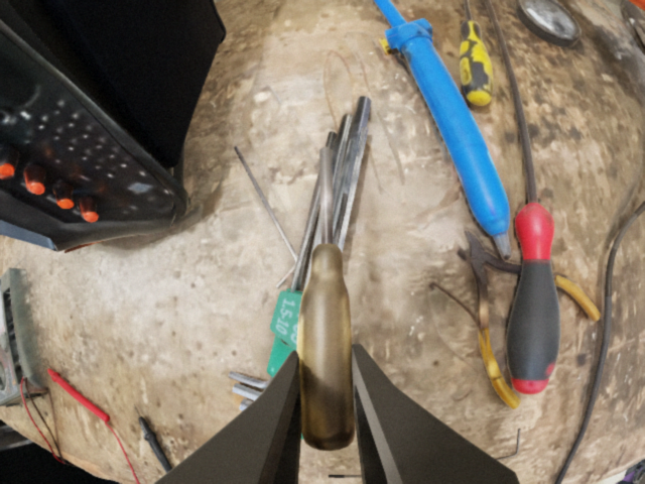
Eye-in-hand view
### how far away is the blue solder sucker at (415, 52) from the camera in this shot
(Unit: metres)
0.192m

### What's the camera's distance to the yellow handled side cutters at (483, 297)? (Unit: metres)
0.172m

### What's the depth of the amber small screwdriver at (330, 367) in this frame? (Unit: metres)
0.095m

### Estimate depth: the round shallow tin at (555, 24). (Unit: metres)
0.192m

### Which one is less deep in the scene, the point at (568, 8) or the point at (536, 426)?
The point at (536, 426)

